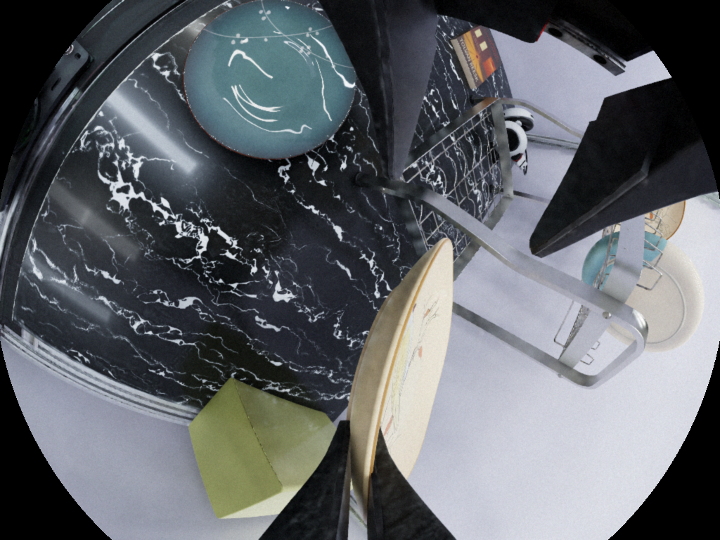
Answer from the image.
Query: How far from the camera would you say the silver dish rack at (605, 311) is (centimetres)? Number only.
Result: 15.0
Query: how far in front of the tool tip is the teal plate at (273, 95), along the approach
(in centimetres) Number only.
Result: 16.2
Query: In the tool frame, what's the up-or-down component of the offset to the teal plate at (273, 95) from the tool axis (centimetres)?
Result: 26.9 up
